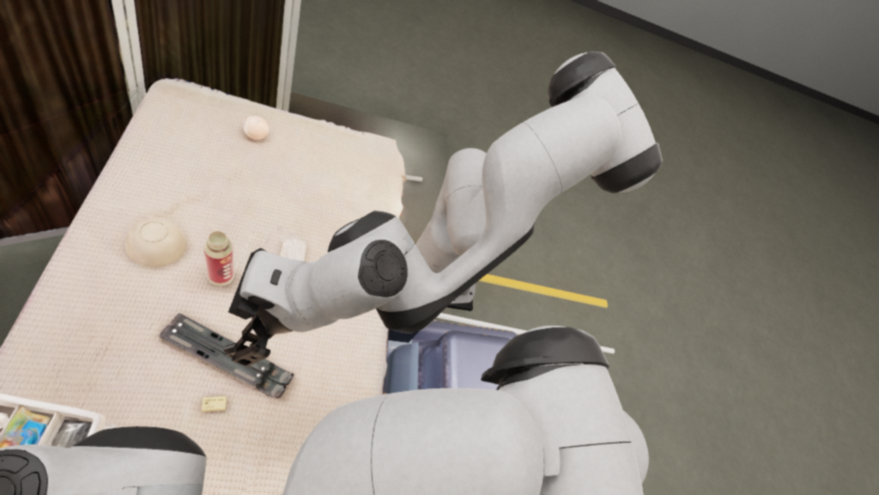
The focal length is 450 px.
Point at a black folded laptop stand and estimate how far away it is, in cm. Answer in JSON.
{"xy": [196, 333], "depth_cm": 93.7}
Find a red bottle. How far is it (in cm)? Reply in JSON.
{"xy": [215, 271], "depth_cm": 95.8}
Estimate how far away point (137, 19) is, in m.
1.068
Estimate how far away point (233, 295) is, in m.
1.019
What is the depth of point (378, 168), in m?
1.354
